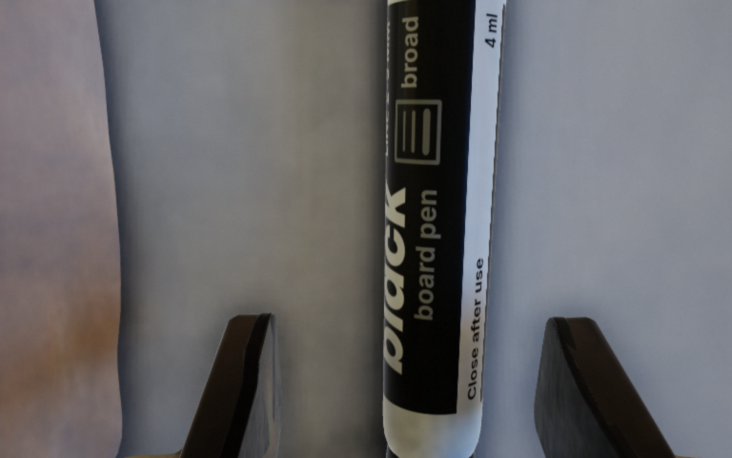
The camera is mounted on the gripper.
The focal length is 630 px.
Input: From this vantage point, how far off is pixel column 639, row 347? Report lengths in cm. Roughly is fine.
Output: 12 cm.
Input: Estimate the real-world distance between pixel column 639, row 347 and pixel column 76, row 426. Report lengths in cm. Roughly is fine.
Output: 10 cm or so.
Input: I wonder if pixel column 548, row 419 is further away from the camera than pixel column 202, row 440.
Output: Yep
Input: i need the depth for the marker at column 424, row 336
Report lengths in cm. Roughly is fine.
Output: It's roughly 10 cm from the lens.
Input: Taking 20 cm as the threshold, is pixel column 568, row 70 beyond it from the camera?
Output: Nope
